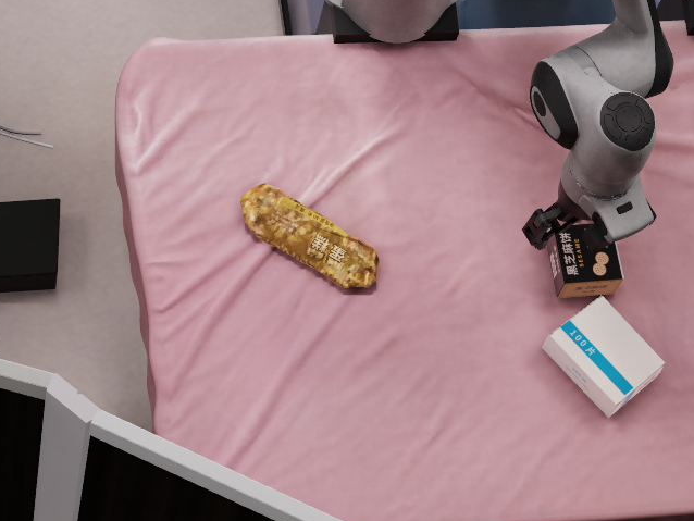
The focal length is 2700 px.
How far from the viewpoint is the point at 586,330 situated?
351.4cm

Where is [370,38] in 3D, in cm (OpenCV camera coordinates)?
(3.2, -30.2, 367.4)

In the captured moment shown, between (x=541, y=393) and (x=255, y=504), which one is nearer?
(x=255, y=504)

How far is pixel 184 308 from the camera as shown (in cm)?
349.8

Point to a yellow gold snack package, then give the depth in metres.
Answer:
(338, 251), 3.528 metres

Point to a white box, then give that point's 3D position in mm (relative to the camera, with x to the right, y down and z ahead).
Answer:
[590,345], at (316, 110, 3506)

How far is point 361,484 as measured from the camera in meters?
3.442

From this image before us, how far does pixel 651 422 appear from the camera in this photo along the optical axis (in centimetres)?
352.9

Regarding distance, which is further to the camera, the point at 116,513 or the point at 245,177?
the point at 245,177

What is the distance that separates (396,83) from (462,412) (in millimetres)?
478

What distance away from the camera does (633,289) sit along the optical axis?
11.805ft

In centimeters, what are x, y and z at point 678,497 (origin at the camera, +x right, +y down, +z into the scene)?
(43.0, 30.8, 349.4)

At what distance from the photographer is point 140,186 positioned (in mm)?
3558

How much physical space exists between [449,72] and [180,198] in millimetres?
421

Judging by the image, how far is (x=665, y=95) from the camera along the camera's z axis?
3.717 metres

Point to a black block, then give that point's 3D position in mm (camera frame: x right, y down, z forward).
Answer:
(10, 257), at (-525, -5, 4204)

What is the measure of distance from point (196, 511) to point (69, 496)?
16.6 centimetres

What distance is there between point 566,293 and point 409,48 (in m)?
0.412

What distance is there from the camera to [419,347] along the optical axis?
11.564 feet

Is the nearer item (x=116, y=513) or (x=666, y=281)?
(x=116, y=513)
